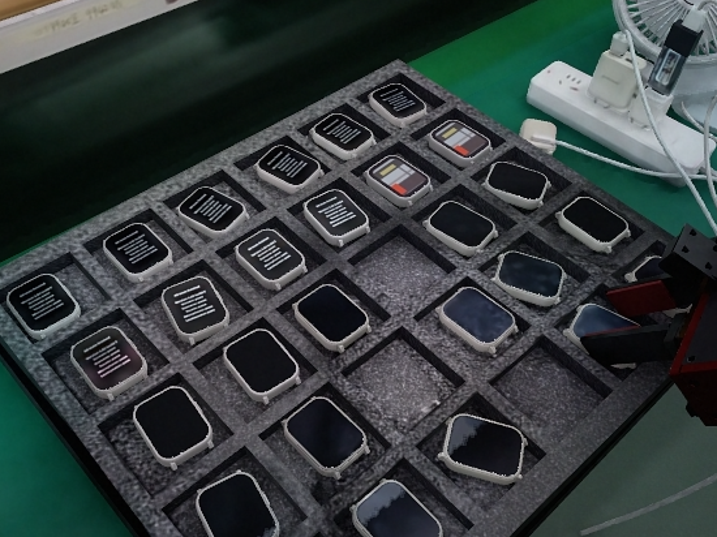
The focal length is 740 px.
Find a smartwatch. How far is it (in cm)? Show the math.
Pixel: (462, 316)
Opposite edges: (449, 298), (504, 340)
Apparent span = sqrt((504 - 449)^2 + (340 - 298)^2) = 69 px
Real span: about 4.8 cm
Depth = focal length * real span / apparent span = 740 * 4.8 / 69 = 51.5 cm
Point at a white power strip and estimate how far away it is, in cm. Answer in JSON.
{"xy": [614, 128], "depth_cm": 72.5}
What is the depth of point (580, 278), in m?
0.554
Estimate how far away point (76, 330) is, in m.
0.501
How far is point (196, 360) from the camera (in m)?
0.489
